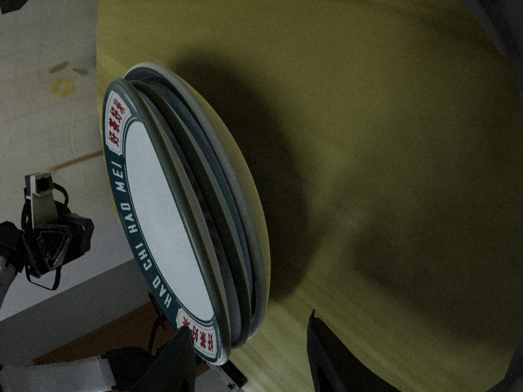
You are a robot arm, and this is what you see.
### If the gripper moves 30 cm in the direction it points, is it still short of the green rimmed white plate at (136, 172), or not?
nope

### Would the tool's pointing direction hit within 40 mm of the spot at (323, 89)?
nope

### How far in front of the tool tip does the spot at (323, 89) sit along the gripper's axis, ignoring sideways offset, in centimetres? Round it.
approx. 4 cm

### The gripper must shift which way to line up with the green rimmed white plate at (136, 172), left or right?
left

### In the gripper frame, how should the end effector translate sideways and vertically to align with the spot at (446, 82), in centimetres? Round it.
right by 7 cm; up by 10 cm

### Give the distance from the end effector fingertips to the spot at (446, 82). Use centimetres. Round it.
approx. 12 cm

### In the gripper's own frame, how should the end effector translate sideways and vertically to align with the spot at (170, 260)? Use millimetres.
left by 59 mm; down by 32 mm

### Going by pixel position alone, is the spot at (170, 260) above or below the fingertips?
above

